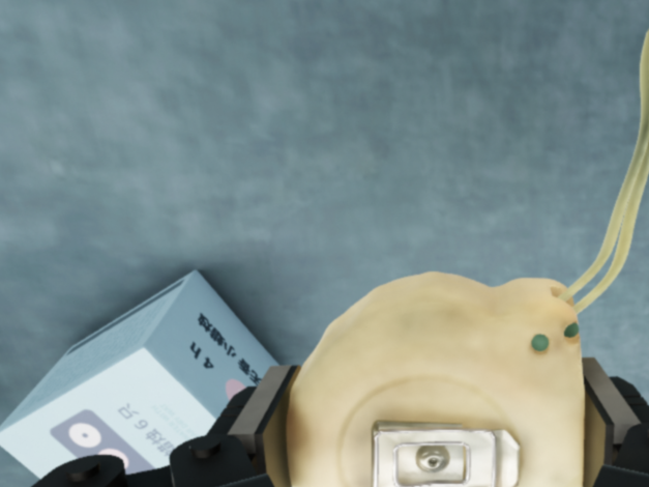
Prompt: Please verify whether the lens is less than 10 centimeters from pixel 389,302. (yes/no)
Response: no

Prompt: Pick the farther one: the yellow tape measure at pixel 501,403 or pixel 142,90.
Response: pixel 142,90

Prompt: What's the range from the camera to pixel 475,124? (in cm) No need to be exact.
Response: 28 centimeters

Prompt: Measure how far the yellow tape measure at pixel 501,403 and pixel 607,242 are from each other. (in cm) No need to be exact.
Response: 6 centimeters

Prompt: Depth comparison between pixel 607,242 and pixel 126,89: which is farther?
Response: pixel 126,89

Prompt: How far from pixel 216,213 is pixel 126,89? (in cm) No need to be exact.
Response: 6 centimeters

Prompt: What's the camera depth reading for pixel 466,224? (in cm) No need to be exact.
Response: 29 centimeters

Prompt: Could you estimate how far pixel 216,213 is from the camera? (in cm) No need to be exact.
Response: 31 centimeters

